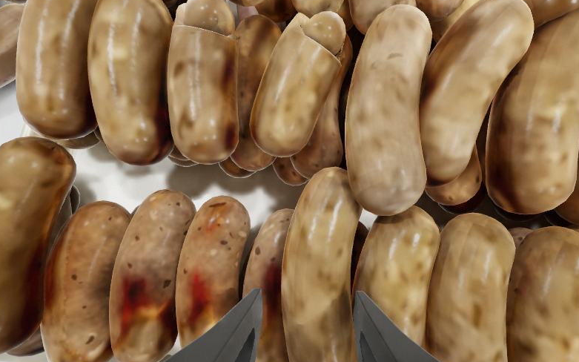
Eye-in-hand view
[request] So how far away from us is the sausage seen at 328,240 in this picture? Answer in a sentence.
[reply] The depth is 10.6 cm.
[request] From this vantage point, how far off is point 359,144? Answer in a sentence.
[reply] That's 10.6 cm.
[request] Depth estimate for point 73,256, please. Tell me briefly.
[reply] Roughly 14.0 cm.
[request] Depth estimate for point 303,205, please. Tell me briefly.
[reply] About 11.6 cm from the camera.
[request] Which object, point 283,262 or point 244,35, has more distance to the camera? Tell me briefly.
[reply] Point 244,35, by depth.
[request] What's the camera's distance to point 44,280? Tell me briefly.
[reply] Approximately 14.0 cm.
